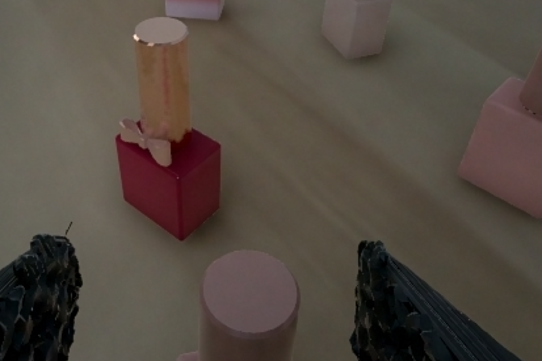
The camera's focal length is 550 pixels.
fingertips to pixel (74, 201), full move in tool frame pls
5.5 cm left, 6.0 cm down, 9.3 cm forward.
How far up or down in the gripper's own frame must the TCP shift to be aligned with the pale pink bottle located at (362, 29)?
2.3 cm down.
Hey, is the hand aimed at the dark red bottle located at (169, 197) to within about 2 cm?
No.
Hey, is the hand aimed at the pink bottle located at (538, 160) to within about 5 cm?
No.
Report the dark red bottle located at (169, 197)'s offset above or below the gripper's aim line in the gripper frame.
4.1 cm down.
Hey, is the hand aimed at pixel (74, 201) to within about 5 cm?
No.
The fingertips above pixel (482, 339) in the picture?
Yes.
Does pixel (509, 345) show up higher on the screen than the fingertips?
No.
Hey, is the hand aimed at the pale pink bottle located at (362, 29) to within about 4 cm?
No.
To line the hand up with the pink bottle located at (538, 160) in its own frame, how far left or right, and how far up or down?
10.9 cm right, 3.4 cm down.
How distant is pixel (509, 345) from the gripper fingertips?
11.9 cm.
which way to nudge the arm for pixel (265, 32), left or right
Right.
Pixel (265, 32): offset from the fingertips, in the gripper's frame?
2.4 cm right, 3.6 cm down, 21.8 cm forward.
